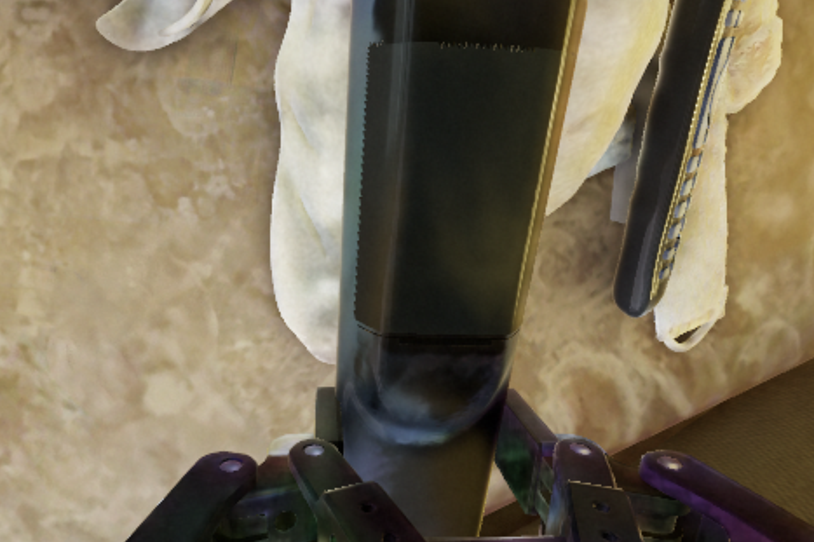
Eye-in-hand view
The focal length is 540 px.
<question>wrist cam: the black remote control located at (670, 162) above or below the jaws' center line, how far
Tell me briefly.</question>
<answer>Approximately 3.0 in up.</answer>
<question>How far in the gripper's pointing direction does the black remote control located at (670, 162) lie beyond the fingertips? Tell me briefly.</question>
<answer>3.1 in along the approach axis.</answer>
<question>Measure the sideways offset of the black remote control located at (670, 162) from the jaws. Tell me briefly.</question>
<answer>About 4.7 in right.</answer>
